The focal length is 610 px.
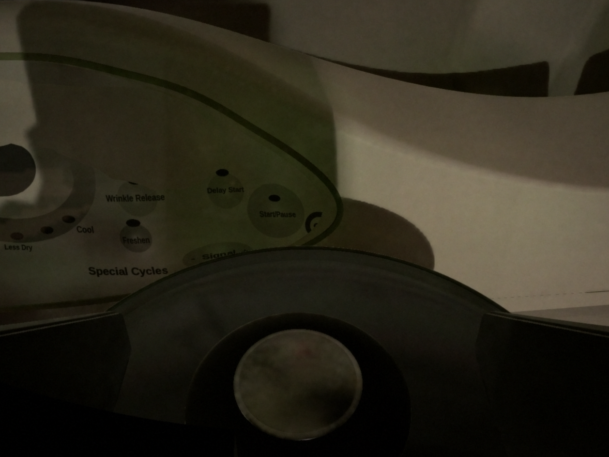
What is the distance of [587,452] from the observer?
0.275 feet

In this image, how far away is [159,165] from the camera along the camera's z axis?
0.327m

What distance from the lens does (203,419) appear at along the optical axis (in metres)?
0.138

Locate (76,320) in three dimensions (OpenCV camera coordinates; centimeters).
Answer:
(-3.9, 1.6, 10.4)

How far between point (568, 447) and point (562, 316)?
12.21 inches

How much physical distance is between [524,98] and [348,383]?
33.8cm

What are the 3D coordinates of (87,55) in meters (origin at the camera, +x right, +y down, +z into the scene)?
(-0.110, -0.088, 0.312)

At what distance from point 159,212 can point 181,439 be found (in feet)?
1.065

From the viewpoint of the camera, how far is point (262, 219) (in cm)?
33.9

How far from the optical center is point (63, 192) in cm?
32.6

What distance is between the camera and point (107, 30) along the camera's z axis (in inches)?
12.22

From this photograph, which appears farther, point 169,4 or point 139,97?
point 169,4

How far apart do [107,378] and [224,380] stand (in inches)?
1.25

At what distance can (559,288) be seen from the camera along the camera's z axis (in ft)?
1.208

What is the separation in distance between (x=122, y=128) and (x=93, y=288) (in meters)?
0.091

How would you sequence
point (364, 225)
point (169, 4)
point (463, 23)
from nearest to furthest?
point (364, 225) < point (169, 4) < point (463, 23)

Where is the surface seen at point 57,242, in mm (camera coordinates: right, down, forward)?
(-134, 7, 333)

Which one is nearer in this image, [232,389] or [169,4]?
[232,389]

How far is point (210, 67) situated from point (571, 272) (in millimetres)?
239

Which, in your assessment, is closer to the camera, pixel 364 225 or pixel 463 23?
pixel 364 225

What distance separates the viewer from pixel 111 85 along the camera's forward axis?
31.6 centimetres

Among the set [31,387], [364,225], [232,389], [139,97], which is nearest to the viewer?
[31,387]

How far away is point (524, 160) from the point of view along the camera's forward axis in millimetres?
362
